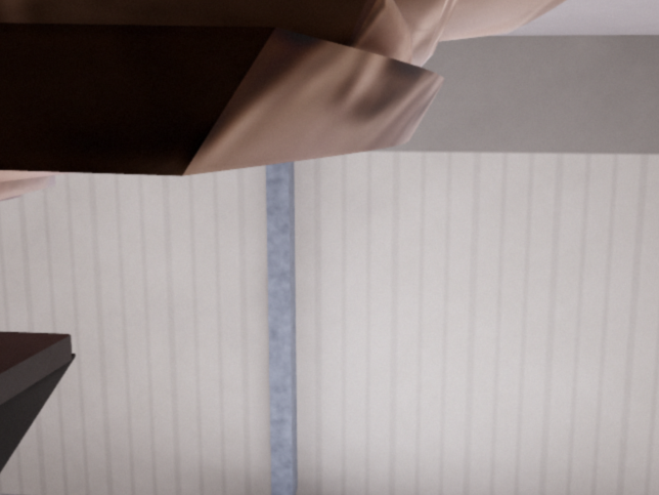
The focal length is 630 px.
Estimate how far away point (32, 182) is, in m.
0.691
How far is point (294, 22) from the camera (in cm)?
16.5
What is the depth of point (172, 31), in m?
0.081
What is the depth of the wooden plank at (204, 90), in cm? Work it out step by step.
Physical size: about 2.0 cm
Endpoints: (203, 173), (205, 25)
Size in the image = sqrt((205 - 203)^2 + (173 - 25)^2) = 148 px
Depth = focal length * physical size / size in the image = 630 * 2.0 / 148 = 8.5 cm
